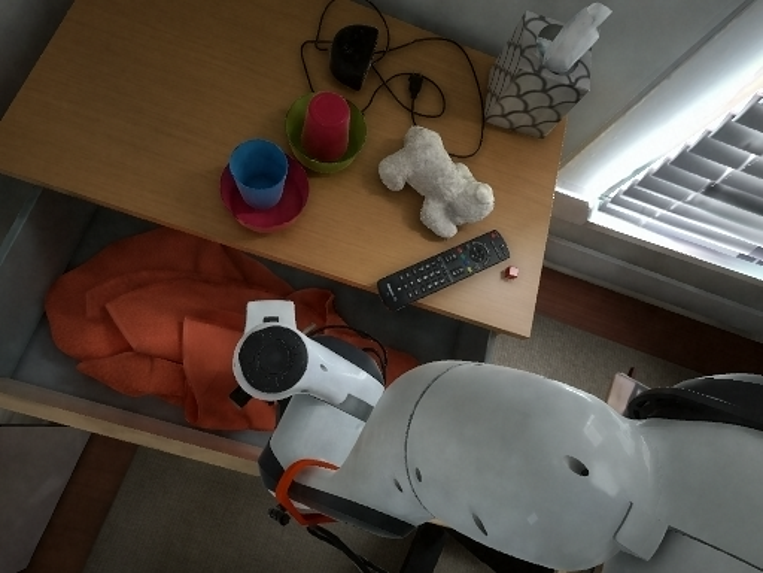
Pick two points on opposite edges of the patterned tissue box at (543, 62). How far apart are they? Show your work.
Physical size ≈ 14.9 cm
Endpoints: (502, 51), (590, 76)
Apparent size = √((590 - 502)² + (76 - 51)²) = 91 px
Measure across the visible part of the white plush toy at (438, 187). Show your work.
Physical size ≈ 15.1 cm
Endpoints: (401, 149), (473, 223)
Apparent size = √((473 - 401)² + (223 - 149)²) = 103 px
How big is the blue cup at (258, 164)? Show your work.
Physical size ≈ 9.2 cm
Endpoints: (258, 139), (258, 208)
Apparent size = 208 - 139 = 69 px
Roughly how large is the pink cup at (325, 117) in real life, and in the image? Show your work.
Physical size ≈ 9.7 cm
Endpoints: (323, 161), (327, 92)
Apparent size = √((327 - 323)² + (161 - 92)²) = 69 px
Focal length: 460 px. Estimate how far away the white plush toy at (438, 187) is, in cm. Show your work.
Distance from the camera = focal length · physical size / apparent size = 460 · 15.1 / 103 = 67.4 cm
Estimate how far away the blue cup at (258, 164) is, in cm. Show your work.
Distance from the camera = focal length · physical size / apparent size = 460 · 9.2 / 69 = 61.3 cm
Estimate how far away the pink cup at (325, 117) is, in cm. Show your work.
Distance from the camera = focal length · physical size / apparent size = 460 · 9.7 / 69 = 64.7 cm
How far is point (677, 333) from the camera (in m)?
1.634
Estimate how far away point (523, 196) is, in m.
0.762
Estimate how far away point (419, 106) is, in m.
0.766
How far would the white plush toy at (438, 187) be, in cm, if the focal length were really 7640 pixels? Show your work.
Distance from the camera = focal length · physical size / apparent size = 7640 · 15.1 / 103 = 1120.0 cm
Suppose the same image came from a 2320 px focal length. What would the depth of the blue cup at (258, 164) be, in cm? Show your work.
Distance from the camera = focal length · physical size / apparent size = 2320 · 9.2 / 69 = 309.3 cm
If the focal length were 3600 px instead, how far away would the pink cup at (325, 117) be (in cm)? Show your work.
Distance from the camera = focal length · physical size / apparent size = 3600 · 9.7 / 69 = 506.1 cm
